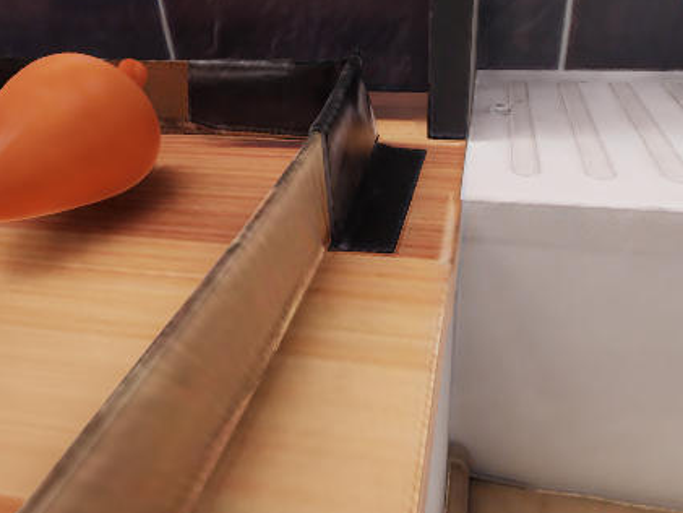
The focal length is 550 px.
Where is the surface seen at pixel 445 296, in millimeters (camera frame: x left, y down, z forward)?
(-19, 7, 98)

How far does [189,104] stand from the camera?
168mm

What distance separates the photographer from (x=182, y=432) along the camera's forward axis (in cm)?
6.3

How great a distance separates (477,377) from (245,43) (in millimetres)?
144

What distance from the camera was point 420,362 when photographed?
0.278 feet

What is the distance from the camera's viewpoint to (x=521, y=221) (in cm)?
12.7

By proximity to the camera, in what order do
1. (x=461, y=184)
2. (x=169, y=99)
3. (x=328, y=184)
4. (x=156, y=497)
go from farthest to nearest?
(x=169, y=99) > (x=461, y=184) > (x=328, y=184) > (x=156, y=497)

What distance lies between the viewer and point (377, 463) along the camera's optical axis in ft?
0.232

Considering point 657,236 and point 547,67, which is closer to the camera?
point 657,236

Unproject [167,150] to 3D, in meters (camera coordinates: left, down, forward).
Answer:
(0.051, -0.032, 0.165)

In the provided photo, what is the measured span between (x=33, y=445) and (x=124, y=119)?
70mm

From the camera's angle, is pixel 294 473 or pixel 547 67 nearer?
pixel 294 473

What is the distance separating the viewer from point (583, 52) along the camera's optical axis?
0.208 m

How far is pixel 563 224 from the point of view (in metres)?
0.125

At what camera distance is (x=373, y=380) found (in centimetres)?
8.2

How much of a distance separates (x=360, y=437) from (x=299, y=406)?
10 mm

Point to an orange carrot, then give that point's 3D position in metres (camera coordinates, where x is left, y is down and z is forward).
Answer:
[18,168], at (0.060, -0.017, 0.106)

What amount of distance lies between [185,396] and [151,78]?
0.429 feet
